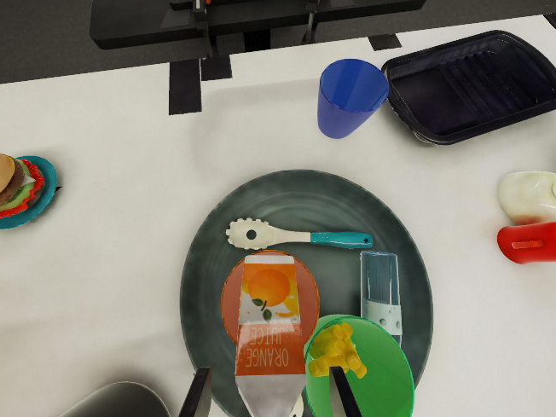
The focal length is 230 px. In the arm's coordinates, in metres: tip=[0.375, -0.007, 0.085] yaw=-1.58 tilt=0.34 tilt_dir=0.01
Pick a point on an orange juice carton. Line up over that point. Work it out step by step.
Orange juice carton: at (263, 329)
Going straight down, the gripper lands at: (269, 347)
Offset right in the picture: about -0.004 m
Offset up in the picture: about 0.020 m
Picture right, in the arm's axes = (cos(yaw), sin(yaw)) = (cos(-1.58), sin(-1.58)) = (-0.009, -1.000)
Picture up, in the arm's axes = (-sin(yaw), cos(yaw)) = (1.000, -0.009)
Move = offset right * picture right + offset up * picture up = -0.004 * (-0.009, -1.000) + 0.020 * (1.000, -0.009) = (0.020, 0.004) m
Goal = tip + move = (0.375, -0.007) + (0.020, 0.004) = (0.395, -0.003) m
Length of the move = sqrt(0.020^2 + 0.004^2) = 0.02040 m
Lined up before moving (within 0.02 m)? 0.02040 >= 0.02, so no
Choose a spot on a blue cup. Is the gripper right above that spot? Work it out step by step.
Blue cup: at (350, 89)
Going straight down, the gripper lands at: (269, 347)
Offset right in the picture: about 0.109 m
Offset up in the picture: about 0.281 m
Picture right, in the arm's axes = (cos(yaw), sin(yaw)) = (cos(-1.58), sin(-1.58)) = (-0.009, -1.000)
Picture up, in the arm's axes = (-sin(yaw), cos(yaw)) = (1.000, -0.009)
Move = offset right * picture right + offset up * picture up = 0.109 * (-0.009, -1.000) + 0.281 * (1.000, -0.009) = (0.280, -0.112) m
Goal = tip + move = (0.375, -0.007) + (0.280, -0.112) = (0.655, -0.119) m
Length of the move = sqrt(0.280^2 + (-0.112)^2) = 0.302 m
Lined up (within 0.02 m)? 0.302 >= 0.02, so no
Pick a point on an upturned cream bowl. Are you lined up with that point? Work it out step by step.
Upturned cream bowl: at (524, 189)
Going straight down, the gripper lands at: (269, 347)
Offset right in the picture: about 0.305 m
Offset up in the picture: about 0.142 m
Picture right, in the arm's axes = (cos(yaw), sin(yaw)) = (cos(-1.58), sin(-1.58)) = (-0.009, -1.000)
Picture up, in the arm's axes = (-sin(yaw), cos(yaw)) = (1.000, -0.009)
Move = offset right * picture right + offset up * picture up = 0.305 * (-0.009, -1.000) + 0.142 * (1.000, -0.009) = (0.139, -0.306) m
Goal = tip + move = (0.375, -0.007) + (0.139, -0.306) = (0.514, -0.313) m
Length of the move = sqrt(0.139^2 + (-0.306)^2) = 0.336 m
Lined up (within 0.02 m)? 0.336 >= 0.02, so no
